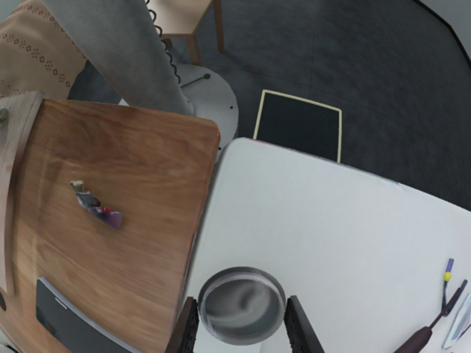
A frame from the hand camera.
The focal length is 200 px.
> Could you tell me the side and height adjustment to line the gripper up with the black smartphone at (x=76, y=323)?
Left 18.0 cm, down 7.5 cm
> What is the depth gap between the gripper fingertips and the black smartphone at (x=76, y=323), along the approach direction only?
Approx. 0.9 cm
